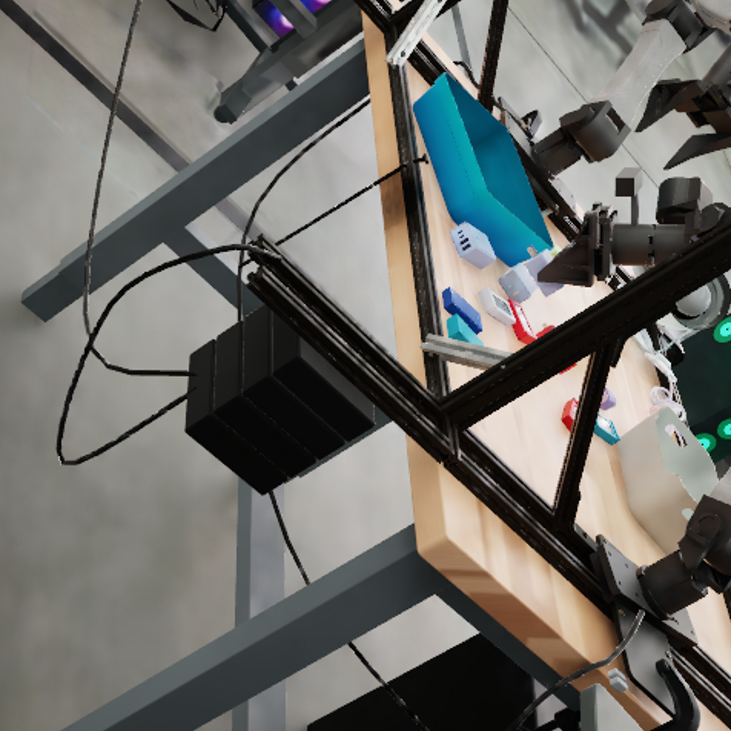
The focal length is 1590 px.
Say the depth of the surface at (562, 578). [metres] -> ~1.79m.
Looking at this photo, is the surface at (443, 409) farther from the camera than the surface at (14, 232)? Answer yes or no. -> No.
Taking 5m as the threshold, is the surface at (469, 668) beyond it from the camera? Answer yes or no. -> No.
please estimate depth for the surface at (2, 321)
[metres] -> ~2.72m.
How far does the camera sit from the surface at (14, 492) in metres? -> ~2.50m.
